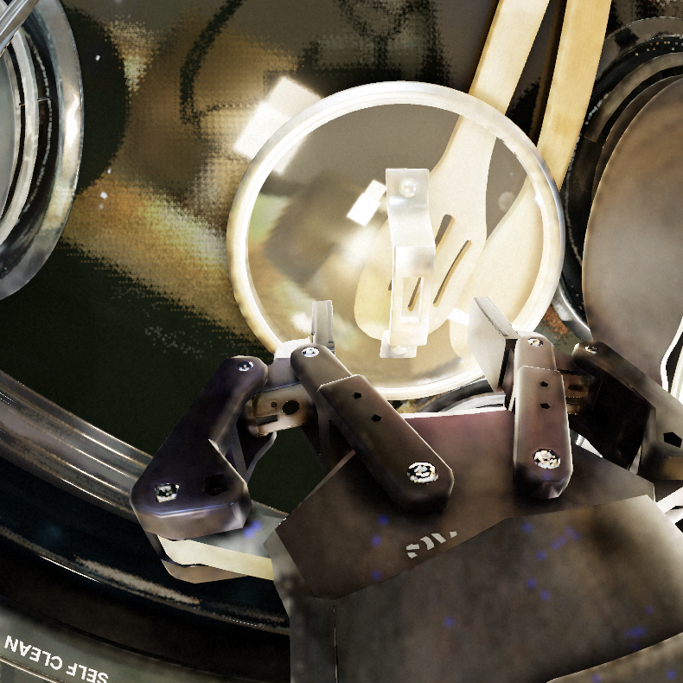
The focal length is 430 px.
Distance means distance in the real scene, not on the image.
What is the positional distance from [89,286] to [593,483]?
0.834 feet

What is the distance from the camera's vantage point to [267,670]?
0.289 meters

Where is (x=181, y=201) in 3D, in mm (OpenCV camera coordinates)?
(-81, -70, 201)

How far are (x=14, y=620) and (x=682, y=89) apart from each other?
450mm

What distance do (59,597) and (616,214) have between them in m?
0.426

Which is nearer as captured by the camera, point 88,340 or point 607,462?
point 607,462

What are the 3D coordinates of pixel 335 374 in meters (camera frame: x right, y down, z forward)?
(-0.002, 0.009, 0.113)

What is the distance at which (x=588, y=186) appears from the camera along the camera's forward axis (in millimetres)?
242

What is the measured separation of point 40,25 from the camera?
0.142m

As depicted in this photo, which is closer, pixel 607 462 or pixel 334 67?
pixel 607 462

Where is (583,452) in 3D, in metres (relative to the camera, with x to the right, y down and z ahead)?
(0.056, 0.026, 0.088)

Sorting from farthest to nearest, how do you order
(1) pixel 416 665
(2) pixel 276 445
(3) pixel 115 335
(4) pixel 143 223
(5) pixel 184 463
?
(2) pixel 276 445, (3) pixel 115 335, (4) pixel 143 223, (5) pixel 184 463, (1) pixel 416 665

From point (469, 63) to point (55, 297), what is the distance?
265 millimetres

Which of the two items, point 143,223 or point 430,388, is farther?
point 430,388

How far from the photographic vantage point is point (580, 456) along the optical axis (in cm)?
8.6

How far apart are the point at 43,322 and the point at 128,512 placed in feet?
0.532

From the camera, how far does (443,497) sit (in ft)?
0.239

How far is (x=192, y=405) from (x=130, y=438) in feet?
0.752

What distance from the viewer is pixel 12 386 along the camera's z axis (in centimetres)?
25.7

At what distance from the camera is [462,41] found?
165mm

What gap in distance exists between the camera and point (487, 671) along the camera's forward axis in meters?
0.032

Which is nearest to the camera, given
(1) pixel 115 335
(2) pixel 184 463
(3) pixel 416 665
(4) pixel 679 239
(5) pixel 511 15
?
(3) pixel 416 665

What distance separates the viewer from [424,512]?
0.241 ft
